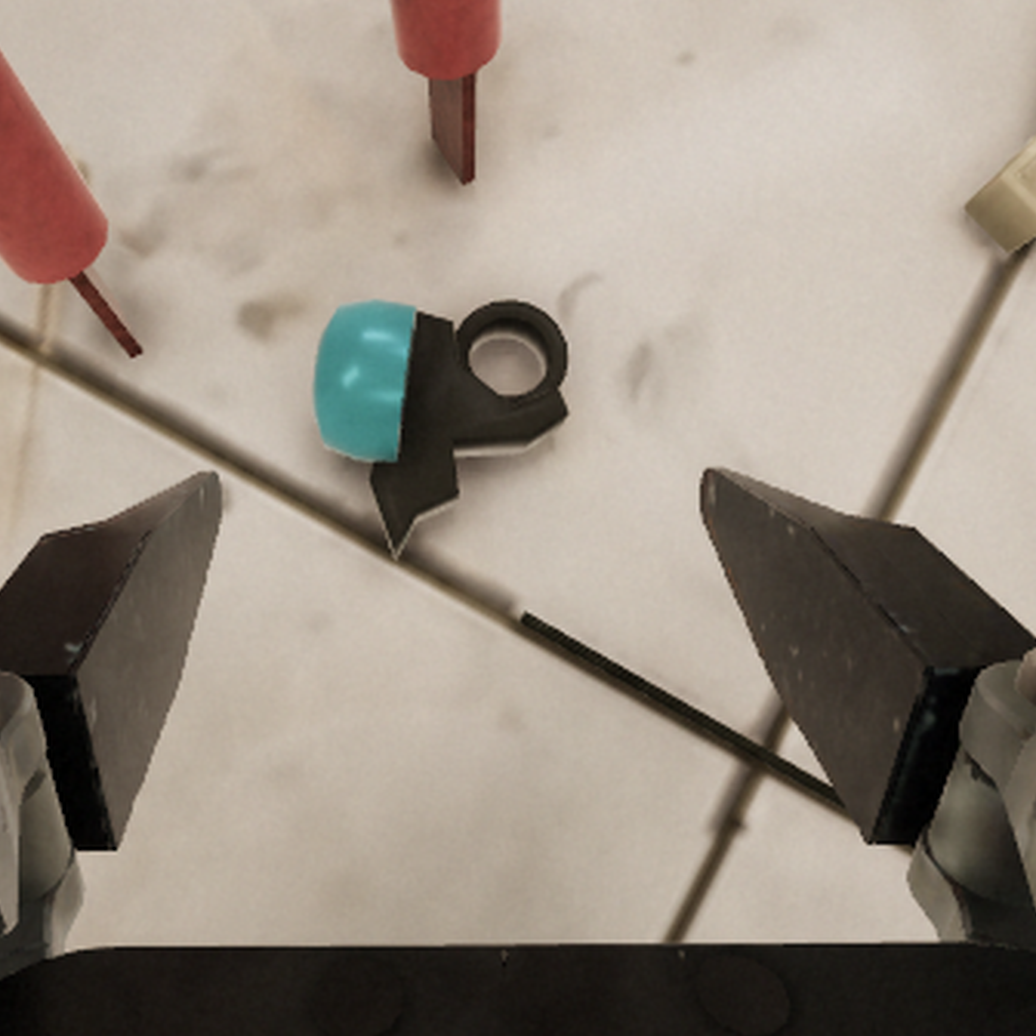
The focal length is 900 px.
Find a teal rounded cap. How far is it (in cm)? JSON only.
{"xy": [368, 399], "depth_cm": 16.8}
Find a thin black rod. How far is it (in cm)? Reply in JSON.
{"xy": [624, 676], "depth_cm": 19.0}
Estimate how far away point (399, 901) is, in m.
0.187
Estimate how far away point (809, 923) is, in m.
0.188
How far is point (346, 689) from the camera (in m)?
0.193
